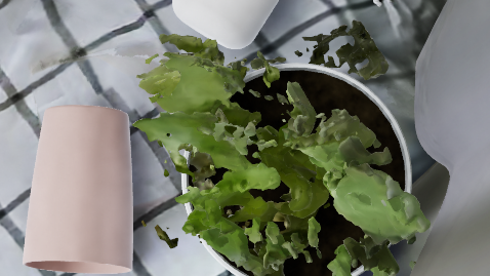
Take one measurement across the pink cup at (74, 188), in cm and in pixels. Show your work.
Physical span: about 6.9 cm
Endpoints: (31, 186), (132, 191)
Span in the image = sqrt((132 - 31)^2 + (191 - 186)^2) = 101 px
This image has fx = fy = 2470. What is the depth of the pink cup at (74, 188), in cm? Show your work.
Distance = focal length * physical span / span in the image = 2470 * 6.9 / 101 = 168.7 cm
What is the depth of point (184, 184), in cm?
157.4
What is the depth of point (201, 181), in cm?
157.2
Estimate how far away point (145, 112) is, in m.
1.737
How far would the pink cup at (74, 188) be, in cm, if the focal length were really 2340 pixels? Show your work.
Distance = focal length * physical span / span in the image = 2340 * 6.9 / 101 = 159.9 cm
